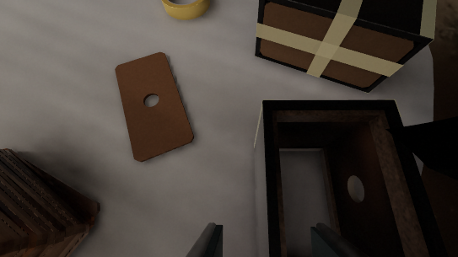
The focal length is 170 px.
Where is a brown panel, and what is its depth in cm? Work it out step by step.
Position in the image: (158, 137)
Endpoints: (124, 115), (180, 96)
Span in pixels = sqrt((180 - 124)**2 + (115 - 96)**2) = 59 px
Actual span ~ 9.3 cm
Depth = focal length * actual span / span in pixels = 170 * 9.3 / 59 = 26.8 cm
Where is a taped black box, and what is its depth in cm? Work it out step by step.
Position in the image: (364, 8)
Endpoints: (259, 0), (434, 39)
Span in pixels = sqrt((434 - 259)**2 + (39 - 0)**2) = 179 px
Actual span ~ 21.3 cm
Depth = focal length * actual span / span in pixels = 170 * 21.3 / 179 = 20.2 cm
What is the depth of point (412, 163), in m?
0.121
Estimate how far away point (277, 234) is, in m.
0.107
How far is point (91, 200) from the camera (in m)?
0.232
